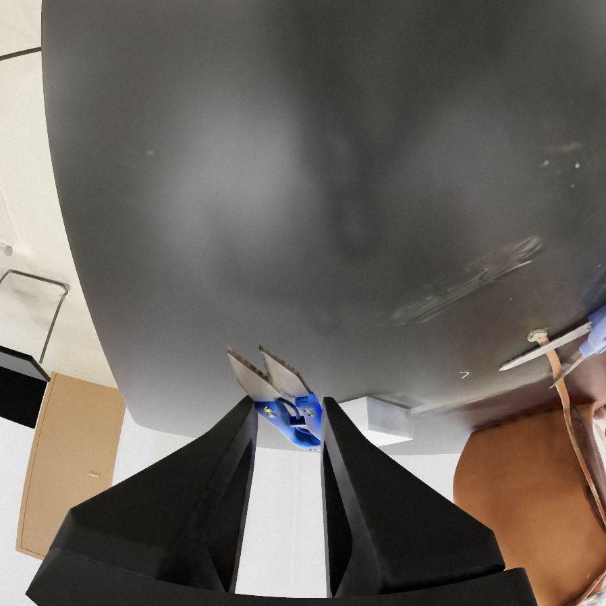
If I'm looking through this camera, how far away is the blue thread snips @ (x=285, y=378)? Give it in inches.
3.5 inches
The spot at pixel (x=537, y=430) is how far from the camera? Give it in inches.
13.9 inches
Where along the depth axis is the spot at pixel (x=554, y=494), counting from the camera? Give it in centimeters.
26.7 centimeters
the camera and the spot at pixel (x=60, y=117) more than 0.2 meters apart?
no
